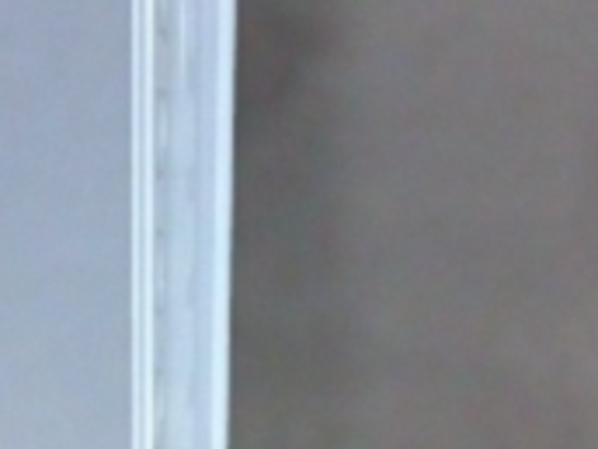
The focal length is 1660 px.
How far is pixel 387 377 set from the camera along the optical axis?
20.4cm

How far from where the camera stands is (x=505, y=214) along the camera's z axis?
0.202 metres

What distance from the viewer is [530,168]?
0.202 m

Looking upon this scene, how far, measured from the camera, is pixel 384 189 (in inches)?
7.98

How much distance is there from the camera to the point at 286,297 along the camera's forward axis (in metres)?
0.204

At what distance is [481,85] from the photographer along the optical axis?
7.93 inches

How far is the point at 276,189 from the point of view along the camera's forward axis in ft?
0.667

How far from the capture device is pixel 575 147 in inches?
7.94
